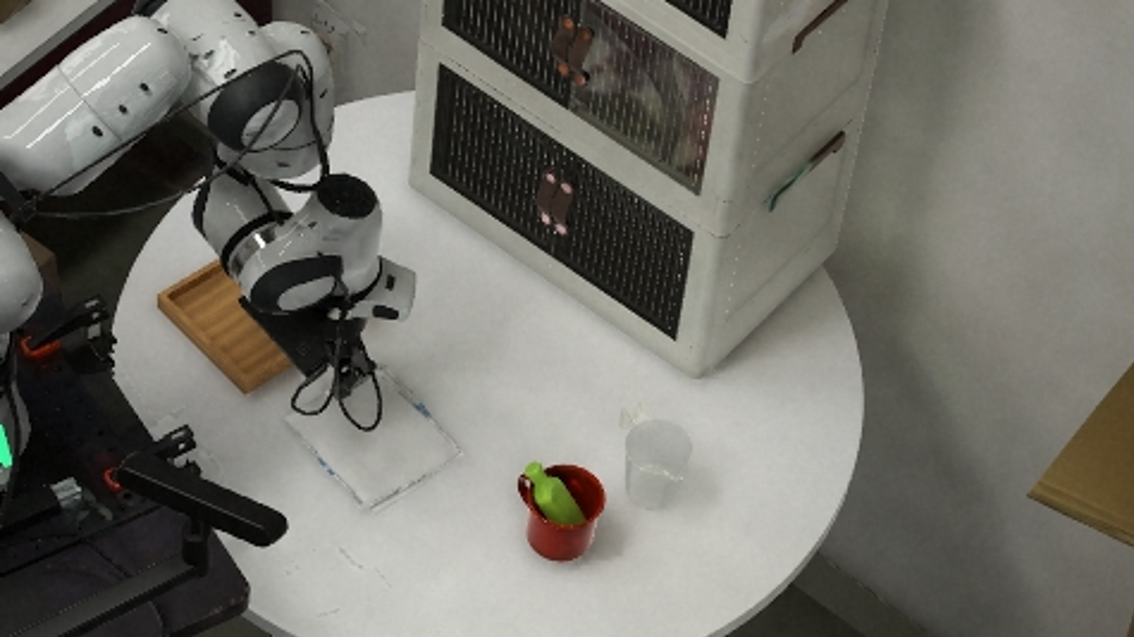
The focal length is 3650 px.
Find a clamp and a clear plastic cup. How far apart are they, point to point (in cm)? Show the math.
Clamp: pixel (75, 316), depth ≈ 406.7 cm
Clear plastic cup: pixel (657, 480), depth ≈ 427.4 cm
Offset across the image ≈ 66.9 cm
Depth offset = 427.4 - 406.7 = 20.7 cm
Distance = √(offset across the image² + depth offset²) = √(66.9² + 20.7²) = 70.0 cm
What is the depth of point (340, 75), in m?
5.18
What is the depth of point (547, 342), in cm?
446.7
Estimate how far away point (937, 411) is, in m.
4.75
